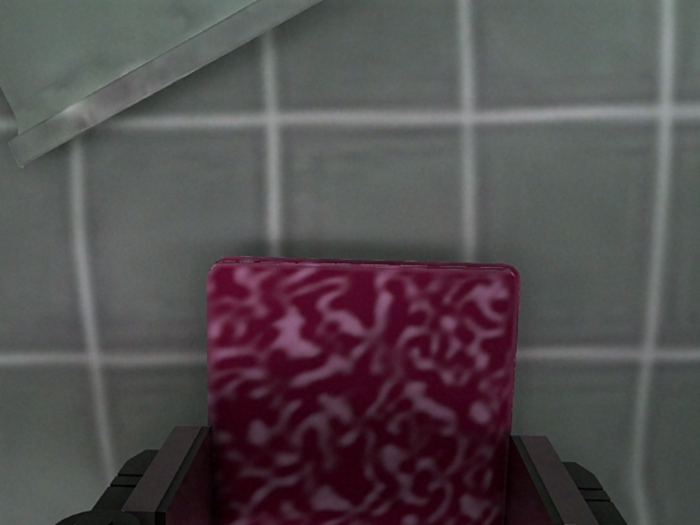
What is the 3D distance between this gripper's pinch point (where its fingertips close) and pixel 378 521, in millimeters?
9

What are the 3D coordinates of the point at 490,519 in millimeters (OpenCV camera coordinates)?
(27, 49, 149)

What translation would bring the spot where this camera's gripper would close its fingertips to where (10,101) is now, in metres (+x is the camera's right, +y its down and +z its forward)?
(-0.067, -0.073, 0.002)

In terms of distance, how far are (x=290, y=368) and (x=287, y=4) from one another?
0.064 meters

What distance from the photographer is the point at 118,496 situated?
4.97 inches

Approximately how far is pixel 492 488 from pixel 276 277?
0.188 feet

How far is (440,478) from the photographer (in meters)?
0.148

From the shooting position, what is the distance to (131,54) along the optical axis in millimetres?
147

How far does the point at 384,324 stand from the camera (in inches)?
5.64

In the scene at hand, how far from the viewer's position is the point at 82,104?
0.137 m

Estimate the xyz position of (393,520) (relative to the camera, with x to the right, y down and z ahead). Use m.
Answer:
(0.008, 0.050, 0.150)

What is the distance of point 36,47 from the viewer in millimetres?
147

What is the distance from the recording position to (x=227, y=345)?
0.145 m

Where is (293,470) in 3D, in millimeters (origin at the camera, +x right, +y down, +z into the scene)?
(-11, 40, 148)

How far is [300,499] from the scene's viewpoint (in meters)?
0.149

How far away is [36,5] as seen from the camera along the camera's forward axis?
0.480ft

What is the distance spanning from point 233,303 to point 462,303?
0.137 ft

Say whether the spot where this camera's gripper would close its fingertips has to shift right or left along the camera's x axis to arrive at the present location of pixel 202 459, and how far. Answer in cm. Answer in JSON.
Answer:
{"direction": "left", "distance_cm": 2.8}

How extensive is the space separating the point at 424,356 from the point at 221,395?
3.8 cm

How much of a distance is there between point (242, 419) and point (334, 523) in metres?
0.027

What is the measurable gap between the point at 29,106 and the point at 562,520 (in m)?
0.120
